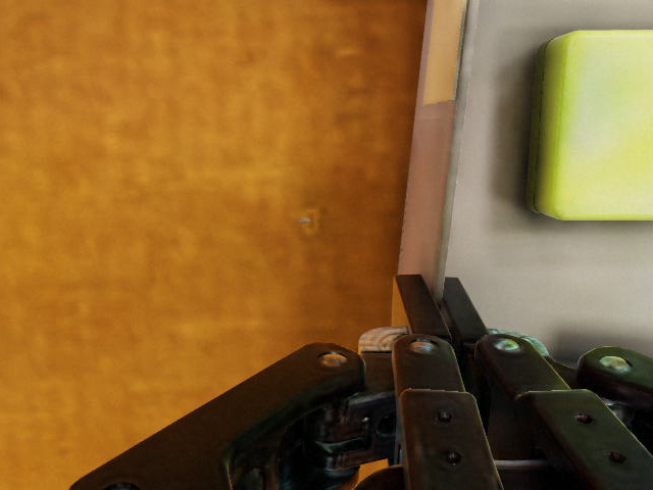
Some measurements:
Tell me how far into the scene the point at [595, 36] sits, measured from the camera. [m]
0.167 metres
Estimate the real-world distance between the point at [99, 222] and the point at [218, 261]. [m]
0.040 metres
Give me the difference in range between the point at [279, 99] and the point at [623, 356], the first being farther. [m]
0.073 metres
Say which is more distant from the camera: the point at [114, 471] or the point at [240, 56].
the point at [240, 56]
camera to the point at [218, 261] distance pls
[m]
0.204 metres
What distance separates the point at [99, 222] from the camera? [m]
0.200 metres
